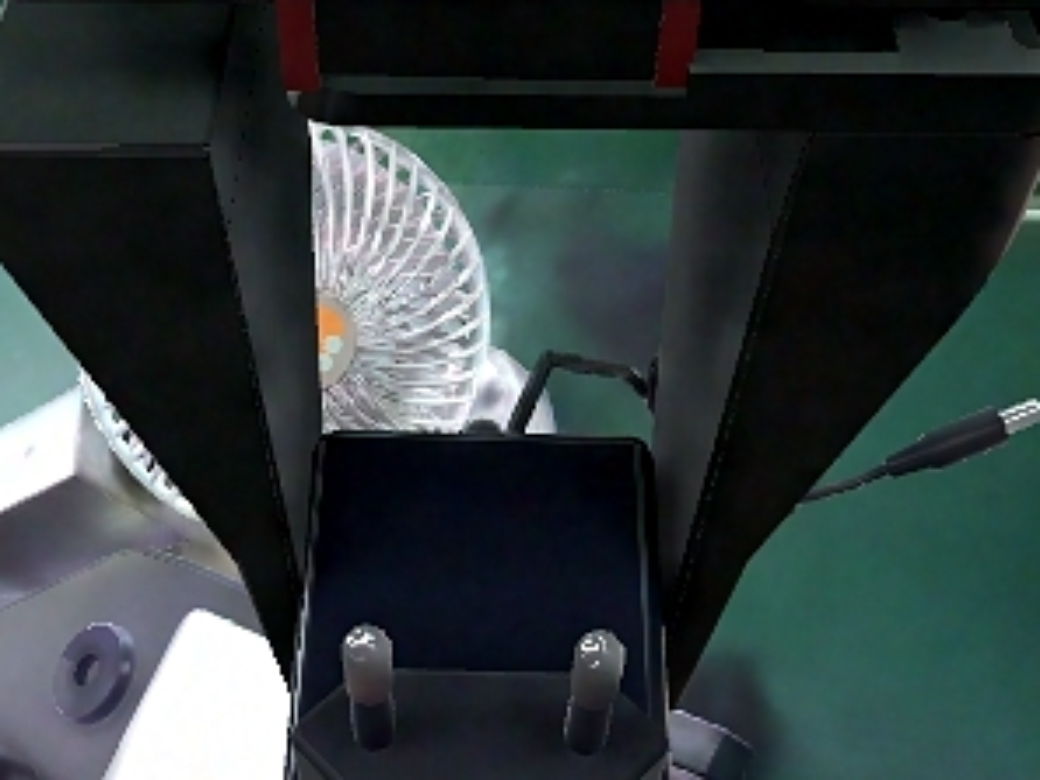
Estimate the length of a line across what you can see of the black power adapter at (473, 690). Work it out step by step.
Physical span ≈ 3.8 cm
Endpoints: (290, 686), (668, 695)
Span in pixels = √((668 − 290)² + (695 − 686)²) = 378 px
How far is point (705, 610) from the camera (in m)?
0.16
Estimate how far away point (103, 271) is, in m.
0.13
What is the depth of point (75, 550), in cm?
73.4
